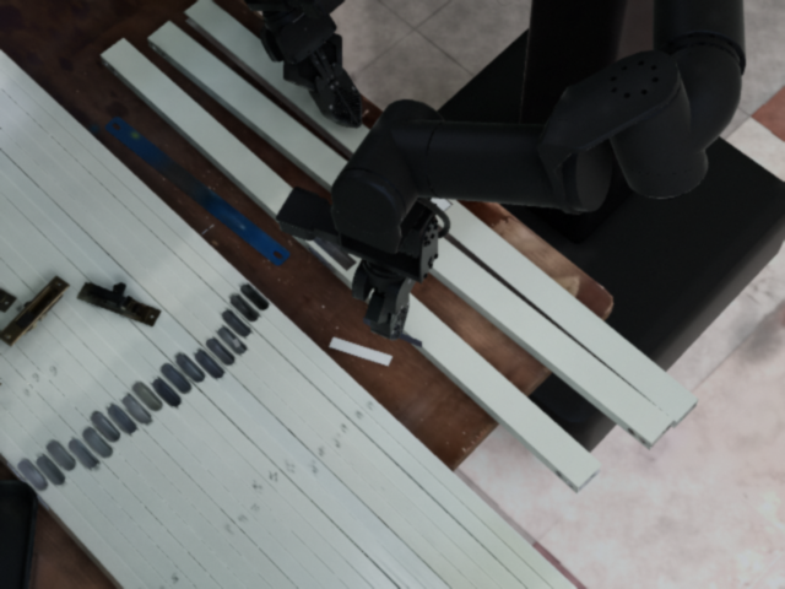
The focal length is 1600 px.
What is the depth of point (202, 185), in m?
2.01
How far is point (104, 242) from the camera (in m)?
1.93
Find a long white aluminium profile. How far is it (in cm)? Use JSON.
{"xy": [309, 392], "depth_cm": 182.9}
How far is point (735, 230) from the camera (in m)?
2.61
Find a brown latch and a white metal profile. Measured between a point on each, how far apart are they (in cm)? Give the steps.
Brown latch: at (38, 304), depth ≈ 188.0 cm
White metal profile: at (507, 308), depth ≈ 190.0 cm
Gap across the image ≈ 55.2 cm
Depth gap = 190.0 − 188.0 = 2.0 cm
Total distance = √(gap across the image² + depth gap²) = √(55.2² + 2.0²) = 55.2 cm
